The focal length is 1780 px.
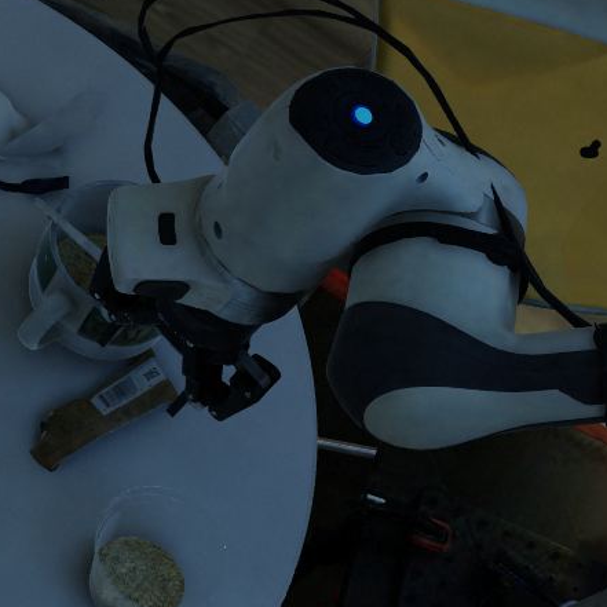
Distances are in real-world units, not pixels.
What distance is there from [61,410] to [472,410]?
43.3cm

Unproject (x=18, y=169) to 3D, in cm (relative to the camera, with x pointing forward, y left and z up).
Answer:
(140.5, 22.5, 10.6)

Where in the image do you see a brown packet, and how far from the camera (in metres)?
(130, 399), 1.323 metres

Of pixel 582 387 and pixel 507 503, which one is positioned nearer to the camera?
pixel 582 387

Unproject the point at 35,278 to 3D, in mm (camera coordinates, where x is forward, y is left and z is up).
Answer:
(1317, 199, 18)

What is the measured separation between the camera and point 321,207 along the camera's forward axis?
3.131 ft

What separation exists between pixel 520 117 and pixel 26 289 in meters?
0.94

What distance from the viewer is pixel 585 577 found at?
1.63 meters

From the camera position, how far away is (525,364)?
37.01 inches

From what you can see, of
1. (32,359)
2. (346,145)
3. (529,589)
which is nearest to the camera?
(346,145)

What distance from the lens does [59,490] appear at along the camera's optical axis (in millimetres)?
1278

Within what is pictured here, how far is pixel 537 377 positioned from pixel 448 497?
687 millimetres

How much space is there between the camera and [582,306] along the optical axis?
2002 millimetres

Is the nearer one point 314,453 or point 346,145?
point 346,145

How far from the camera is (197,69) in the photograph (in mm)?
1937

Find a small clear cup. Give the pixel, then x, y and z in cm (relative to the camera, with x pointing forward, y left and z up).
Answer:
[200,538], at (124.3, 7.2, -16.5)

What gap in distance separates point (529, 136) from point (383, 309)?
1190 mm

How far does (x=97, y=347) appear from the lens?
131.1 centimetres

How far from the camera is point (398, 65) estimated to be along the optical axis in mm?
2062
